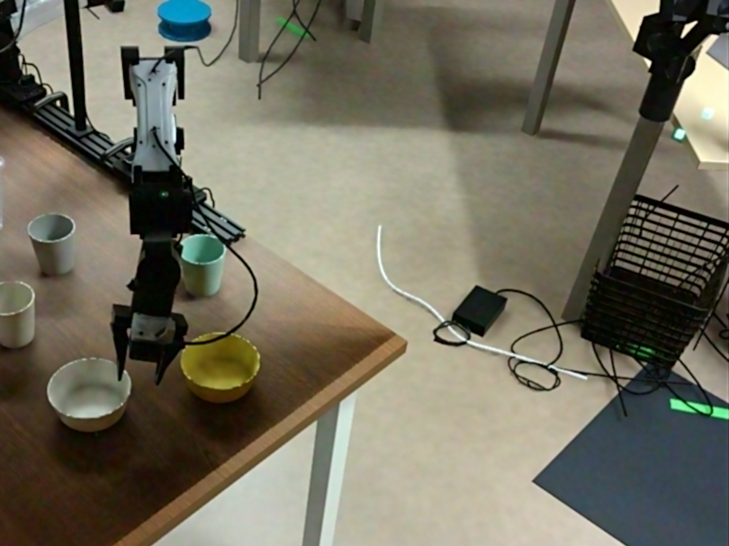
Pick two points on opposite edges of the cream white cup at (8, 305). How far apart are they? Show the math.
Physical size ≈ 10.1 cm
Edges: (8, 281), (8, 346)
Size in pixels = 346 − 281 = 65 px
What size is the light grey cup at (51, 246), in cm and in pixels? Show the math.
Physical size ≈ 10.3 cm
Edges: (51, 214), (51, 275)
Size in pixels = 275 − 214 = 61 px
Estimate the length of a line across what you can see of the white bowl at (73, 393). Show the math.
Physical size ≈ 11.6 cm
Edges: (47, 394), (129, 394)
Size in pixels = 129 − 47 = 82 px
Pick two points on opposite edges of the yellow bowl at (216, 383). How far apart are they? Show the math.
Physical size ≈ 11.6 cm
Edges: (186, 379), (259, 360)
Size in pixels = √((259 − 186)² + (379 − 360)²) = 75 px
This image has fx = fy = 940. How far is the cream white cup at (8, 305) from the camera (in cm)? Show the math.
Depth = focal length × physical size ÷ size in pixels = 940 × 10.1 ÷ 65 = 146.1 cm
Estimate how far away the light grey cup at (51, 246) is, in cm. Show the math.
Depth = focal length × physical size ÷ size in pixels = 940 × 10.3 ÷ 61 = 158.7 cm
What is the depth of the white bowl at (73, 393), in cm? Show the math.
Depth = focal length × physical size ÷ size in pixels = 940 × 11.6 ÷ 82 = 133.0 cm
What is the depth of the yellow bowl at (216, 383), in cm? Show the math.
Depth = focal length × physical size ÷ size in pixels = 940 × 11.6 ÷ 75 = 145.4 cm
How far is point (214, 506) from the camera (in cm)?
217.2
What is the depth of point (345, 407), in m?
1.576
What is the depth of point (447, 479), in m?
2.257
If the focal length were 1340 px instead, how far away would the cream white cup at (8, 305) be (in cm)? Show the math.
Depth = focal length × physical size ÷ size in pixels = 1340 × 10.1 ÷ 65 = 208.2 cm
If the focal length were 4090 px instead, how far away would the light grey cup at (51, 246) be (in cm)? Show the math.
Depth = focal length × physical size ÷ size in pixels = 4090 × 10.3 ÷ 61 = 690.6 cm
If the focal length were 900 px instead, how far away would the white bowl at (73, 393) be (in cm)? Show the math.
Depth = focal length × physical size ÷ size in pixels = 900 × 11.6 ÷ 82 = 127.3 cm
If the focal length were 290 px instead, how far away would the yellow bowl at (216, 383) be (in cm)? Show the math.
Depth = focal length × physical size ÷ size in pixels = 290 × 11.6 ÷ 75 = 44.9 cm
